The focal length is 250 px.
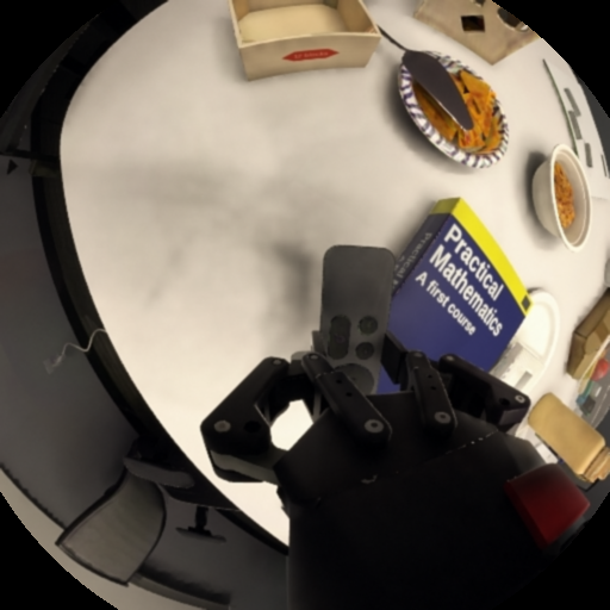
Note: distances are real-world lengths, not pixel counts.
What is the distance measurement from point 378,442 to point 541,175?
0.38 meters

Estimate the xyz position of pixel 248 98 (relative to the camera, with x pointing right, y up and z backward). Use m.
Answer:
(-0.058, 0.213, -0.186)

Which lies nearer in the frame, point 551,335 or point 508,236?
point 508,236

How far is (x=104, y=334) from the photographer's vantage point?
1.05 m

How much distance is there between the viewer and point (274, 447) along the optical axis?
73mm

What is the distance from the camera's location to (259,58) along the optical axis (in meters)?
0.14

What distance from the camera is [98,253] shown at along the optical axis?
0.724ft

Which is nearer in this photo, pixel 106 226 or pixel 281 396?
pixel 281 396

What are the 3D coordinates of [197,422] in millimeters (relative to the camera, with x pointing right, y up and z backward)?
(-151, -164, -295)

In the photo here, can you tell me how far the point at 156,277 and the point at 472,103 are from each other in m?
0.41

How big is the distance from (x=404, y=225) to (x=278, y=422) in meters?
0.28

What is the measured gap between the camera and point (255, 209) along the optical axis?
22.3cm

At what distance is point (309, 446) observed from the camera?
0.07 metres

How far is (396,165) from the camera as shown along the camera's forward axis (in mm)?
215

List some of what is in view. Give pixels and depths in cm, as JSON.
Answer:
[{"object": "white bowl", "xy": [572, 243], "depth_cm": 19.5}, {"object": "orange chip", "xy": [478, 89], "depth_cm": 15.2}, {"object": "patterned bowl", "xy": [473, 159], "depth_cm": 17.9}, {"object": "chair", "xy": [137, 491], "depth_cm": 64.1}]

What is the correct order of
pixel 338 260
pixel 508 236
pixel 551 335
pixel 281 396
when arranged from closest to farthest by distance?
pixel 281 396, pixel 338 260, pixel 508 236, pixel 551 335

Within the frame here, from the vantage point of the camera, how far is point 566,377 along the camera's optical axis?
13.51 inches

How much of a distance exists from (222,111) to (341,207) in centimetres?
16.4
